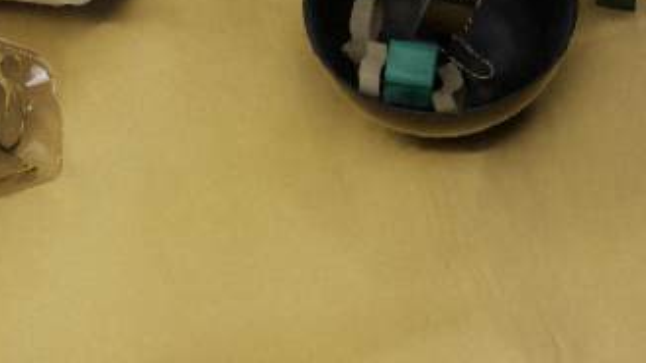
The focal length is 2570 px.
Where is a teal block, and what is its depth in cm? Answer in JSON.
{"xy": [419, 83], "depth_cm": 161.7}
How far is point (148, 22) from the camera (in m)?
1.693
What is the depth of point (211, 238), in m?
1.605
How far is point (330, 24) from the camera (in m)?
1.649
